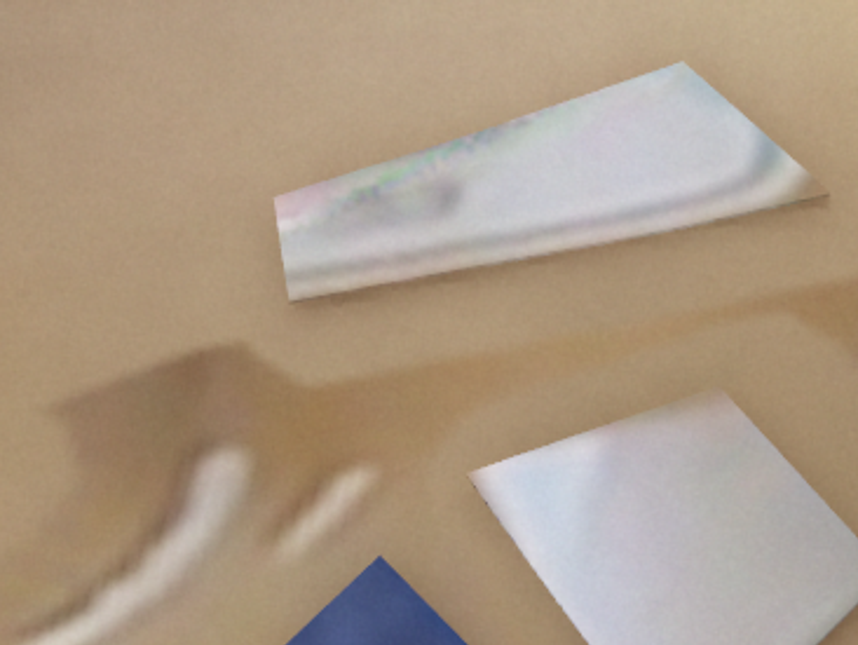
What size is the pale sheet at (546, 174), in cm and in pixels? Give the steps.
Real size: about 7.3 cm
Opposite edges: (278, 235), (756, 128)
Size in the image = sqrt((756 - 278)^2 + (235 - 128)^2) = 490 px
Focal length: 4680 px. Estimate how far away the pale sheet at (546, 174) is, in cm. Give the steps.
Depth = focal length * real size / size in the image = 4680 * 7.3 / 490 = 69.7 cm
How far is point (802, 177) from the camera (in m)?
0.69
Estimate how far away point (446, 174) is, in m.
0.70
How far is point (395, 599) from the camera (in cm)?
66.4
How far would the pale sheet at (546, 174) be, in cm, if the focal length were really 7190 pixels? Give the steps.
Depth = focal length * real size / size in the image = 7190 * 7.3 / 490 = 107.1 cm
